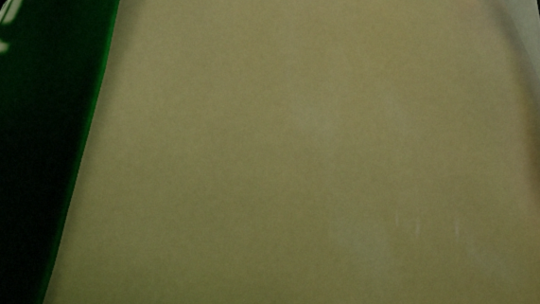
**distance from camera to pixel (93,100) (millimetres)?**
64 mm

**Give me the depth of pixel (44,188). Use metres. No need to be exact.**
0.06 m

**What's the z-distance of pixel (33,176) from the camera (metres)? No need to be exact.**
0.06 m

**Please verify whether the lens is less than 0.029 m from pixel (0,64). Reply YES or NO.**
NO

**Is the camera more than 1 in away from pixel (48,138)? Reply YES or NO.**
YES

